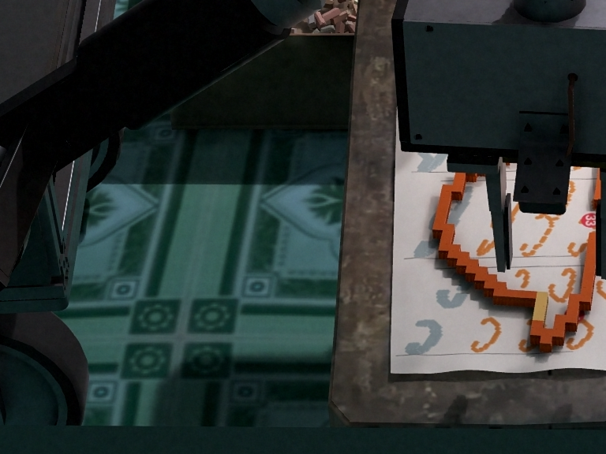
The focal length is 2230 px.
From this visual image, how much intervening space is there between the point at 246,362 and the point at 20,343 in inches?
9.33

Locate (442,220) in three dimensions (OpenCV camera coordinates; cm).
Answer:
(8.2, -0.4, 131.3)

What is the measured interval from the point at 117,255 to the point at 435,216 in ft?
1.735

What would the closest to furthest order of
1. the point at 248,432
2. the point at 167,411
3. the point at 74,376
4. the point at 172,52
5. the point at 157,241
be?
the point at 248,432 < the point at 172,52 < the point at 74,376 < the point at 167,411 < the point at 157,241

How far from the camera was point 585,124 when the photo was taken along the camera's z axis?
3.674 feet

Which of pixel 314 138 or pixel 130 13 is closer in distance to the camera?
pixel 130 13

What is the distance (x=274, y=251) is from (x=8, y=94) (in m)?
0.484

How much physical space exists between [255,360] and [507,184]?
0.407 m

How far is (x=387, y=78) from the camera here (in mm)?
1444

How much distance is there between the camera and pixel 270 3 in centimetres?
104.4

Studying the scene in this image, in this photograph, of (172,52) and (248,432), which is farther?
(172,52)

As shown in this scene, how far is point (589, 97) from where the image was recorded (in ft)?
3.636

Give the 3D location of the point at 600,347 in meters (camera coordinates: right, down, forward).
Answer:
(0.164, 0.067, 1.229)

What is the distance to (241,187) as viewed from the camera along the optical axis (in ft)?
6.092

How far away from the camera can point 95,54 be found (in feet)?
3.562

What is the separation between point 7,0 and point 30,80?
0.305 ft

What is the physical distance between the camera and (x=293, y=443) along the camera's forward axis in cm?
52.9

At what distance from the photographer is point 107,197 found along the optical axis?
1862mm

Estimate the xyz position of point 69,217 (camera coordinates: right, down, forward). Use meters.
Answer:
(-0.149, -0.006, 1.420)

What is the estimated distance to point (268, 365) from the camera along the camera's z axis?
5.554ft

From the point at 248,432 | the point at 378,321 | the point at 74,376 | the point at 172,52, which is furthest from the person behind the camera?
the point at 74,376

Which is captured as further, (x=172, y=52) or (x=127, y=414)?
(x=127, y=414)

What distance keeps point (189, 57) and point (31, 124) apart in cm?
10.2
